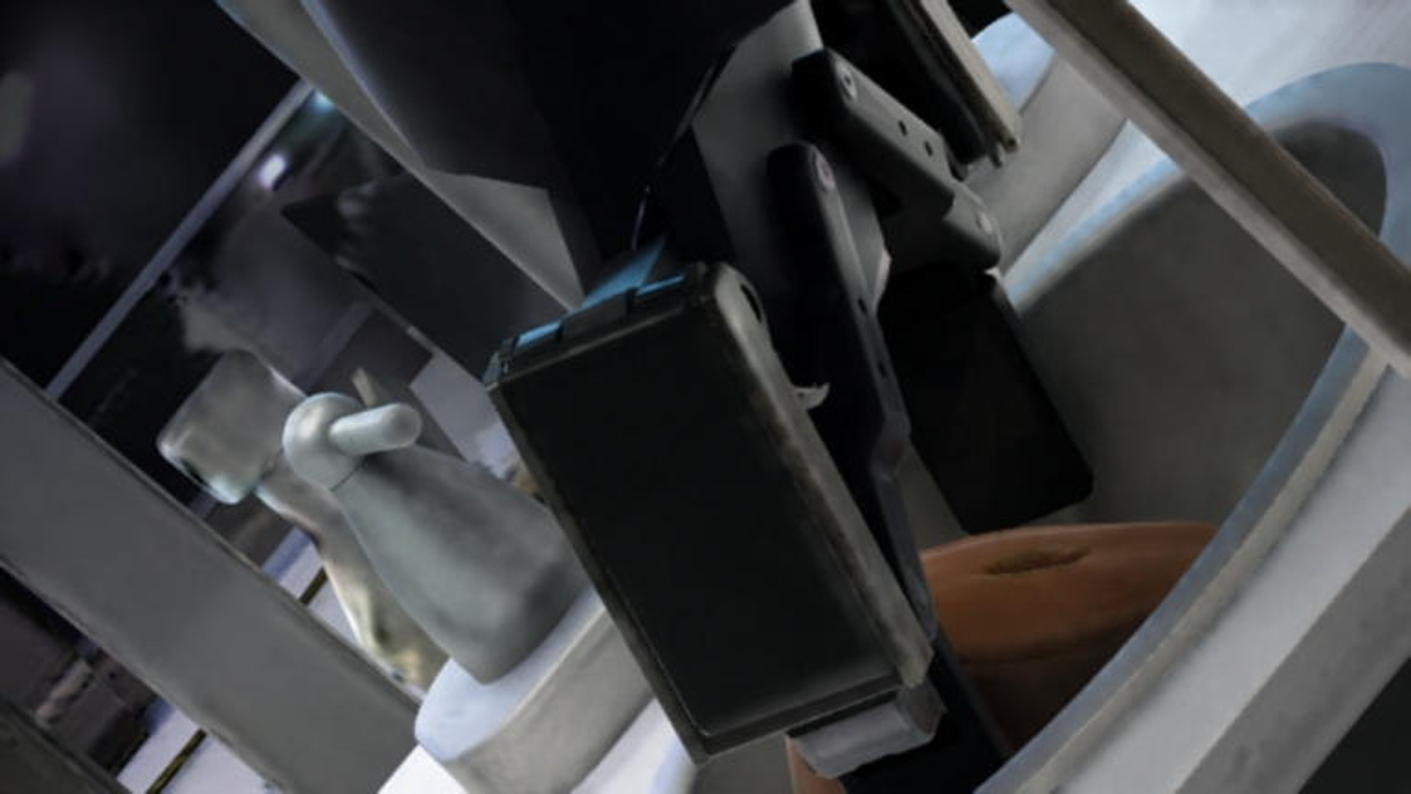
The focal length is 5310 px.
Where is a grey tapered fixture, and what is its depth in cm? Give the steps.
Position in the image: (460, 590)
Edge pixels: (314, 397), (551, 634)
Size in the image = sqrt((551 - 314)**2 + (634 - 397)**2) = 335 px
Real size ~ 5.3 cm
Depth = focal length * real size / size in the image = 5310 * 5.3 / 335 = 84.0 cm
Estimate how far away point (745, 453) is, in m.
0.656
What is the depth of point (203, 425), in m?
2.324
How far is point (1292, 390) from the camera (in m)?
0.794
